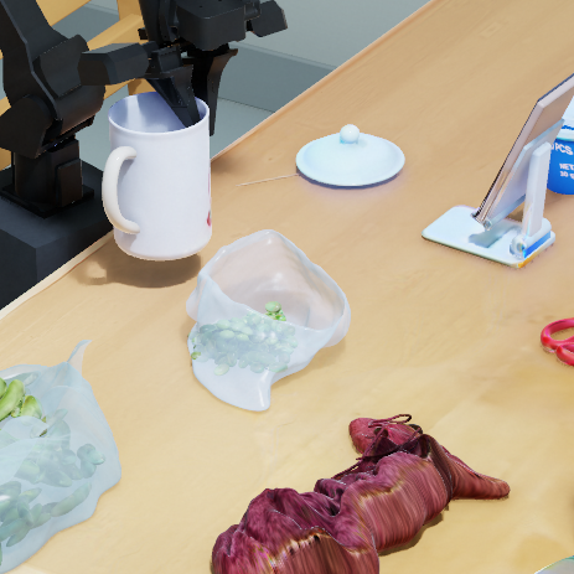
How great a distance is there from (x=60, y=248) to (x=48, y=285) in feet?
0.30

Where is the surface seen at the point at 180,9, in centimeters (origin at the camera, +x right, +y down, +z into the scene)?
(-9.1, -23.8, 367.1)

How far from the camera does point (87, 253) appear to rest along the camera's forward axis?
383.5 cm

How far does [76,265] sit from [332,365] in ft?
0.95

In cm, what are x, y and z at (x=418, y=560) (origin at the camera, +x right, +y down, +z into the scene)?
(10.4, 21.7, 338.6)

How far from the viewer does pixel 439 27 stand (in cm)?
423.2

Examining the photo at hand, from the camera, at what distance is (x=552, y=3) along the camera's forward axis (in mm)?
4279

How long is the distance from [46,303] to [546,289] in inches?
17.28

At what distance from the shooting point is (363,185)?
3.94 metres

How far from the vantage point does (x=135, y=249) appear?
147.28 inches

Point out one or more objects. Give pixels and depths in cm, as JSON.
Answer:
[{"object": "maroon towel", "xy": [253, 559], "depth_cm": 333.5}, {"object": "phone", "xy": [542, 112], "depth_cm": 370.7}, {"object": "china mug", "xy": [150, 205], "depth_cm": 371.5}]

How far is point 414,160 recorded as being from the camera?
398.5 centimetres

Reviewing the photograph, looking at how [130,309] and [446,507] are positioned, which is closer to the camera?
[446,507]

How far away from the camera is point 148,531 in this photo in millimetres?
3429

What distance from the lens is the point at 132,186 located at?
371.4 centimetres

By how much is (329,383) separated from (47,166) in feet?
1.34
